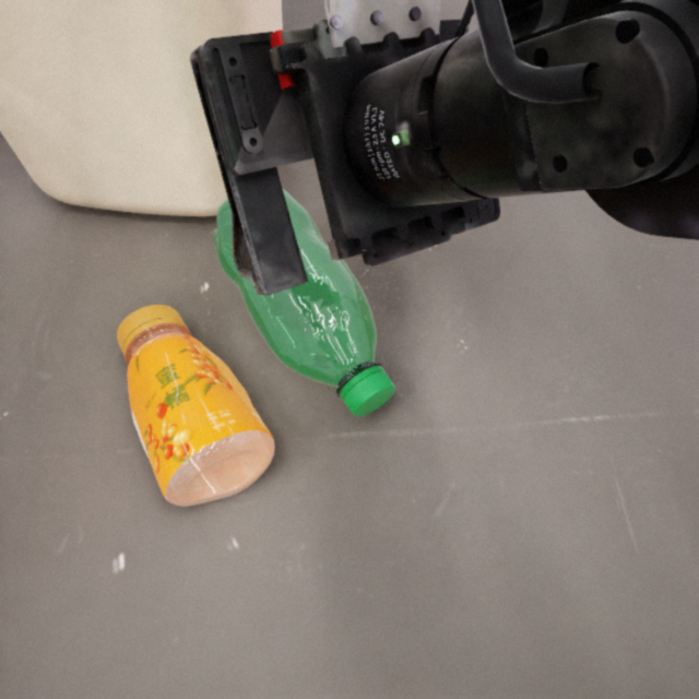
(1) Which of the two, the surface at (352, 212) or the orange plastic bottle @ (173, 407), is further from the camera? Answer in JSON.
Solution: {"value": "orange plastic bottle @ (173, 407)"}
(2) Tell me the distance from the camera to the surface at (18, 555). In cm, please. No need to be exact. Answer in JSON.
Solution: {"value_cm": 33}
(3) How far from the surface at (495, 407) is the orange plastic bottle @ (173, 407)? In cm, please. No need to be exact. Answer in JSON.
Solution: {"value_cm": 20}
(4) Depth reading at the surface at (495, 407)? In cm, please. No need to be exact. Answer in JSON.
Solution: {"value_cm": 38}
